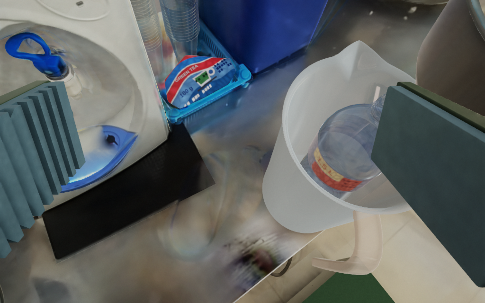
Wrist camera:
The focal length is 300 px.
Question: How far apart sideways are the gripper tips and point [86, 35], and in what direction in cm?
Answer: 14.9 cm to the left

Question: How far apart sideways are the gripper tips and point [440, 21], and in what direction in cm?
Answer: 12.0 cm to the right

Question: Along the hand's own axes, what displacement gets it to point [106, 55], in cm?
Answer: 14.7 cm to the left; 3.5 cm down; 29.7 cm forward

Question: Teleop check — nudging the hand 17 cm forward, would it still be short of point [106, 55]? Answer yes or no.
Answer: Yes

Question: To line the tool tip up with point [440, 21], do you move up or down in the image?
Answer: Up

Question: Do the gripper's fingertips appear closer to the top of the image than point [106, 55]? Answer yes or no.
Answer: No

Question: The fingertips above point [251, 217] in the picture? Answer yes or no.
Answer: Yes

